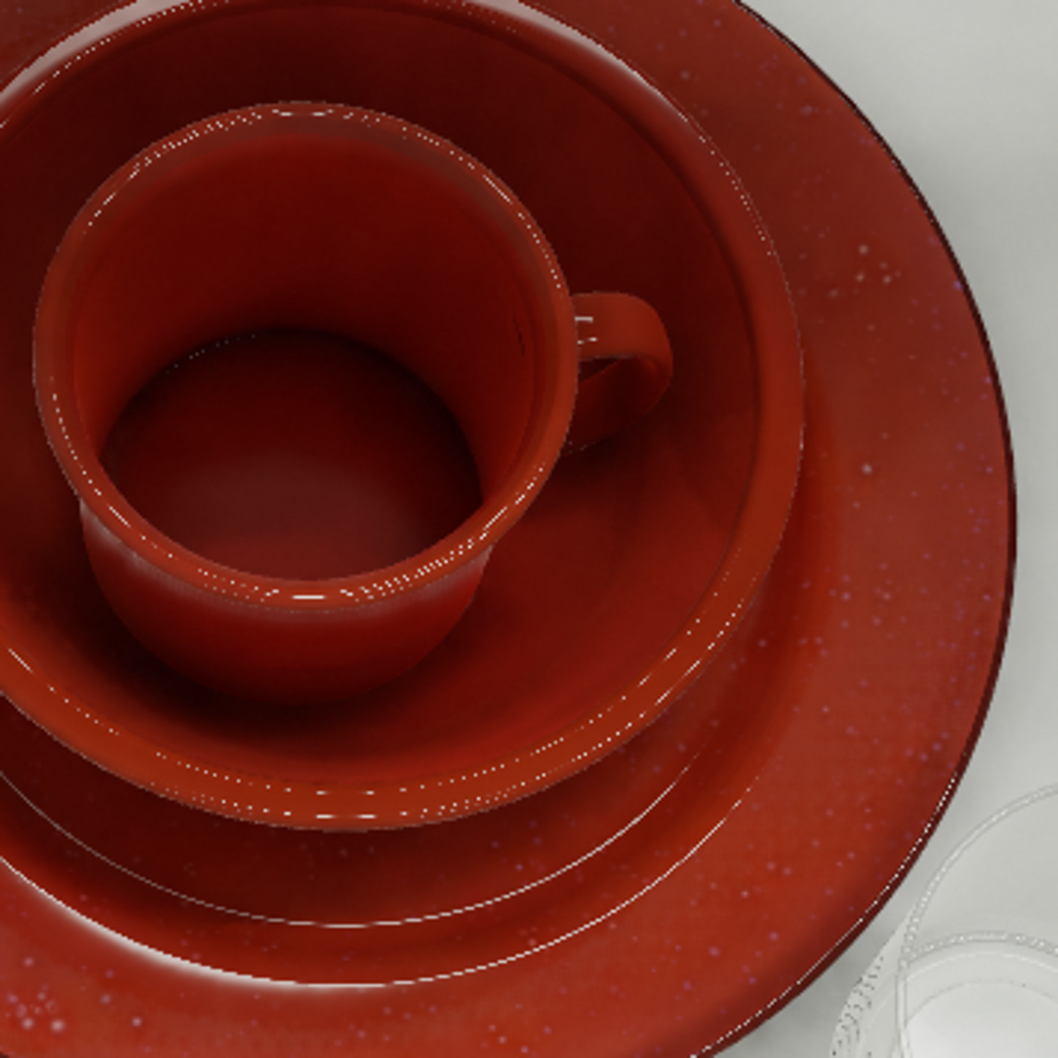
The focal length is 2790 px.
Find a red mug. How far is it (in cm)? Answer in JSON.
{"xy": [380, 446], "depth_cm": 54.8}
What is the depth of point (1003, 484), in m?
0.538
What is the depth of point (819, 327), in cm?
55.0
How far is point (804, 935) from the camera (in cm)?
51.6
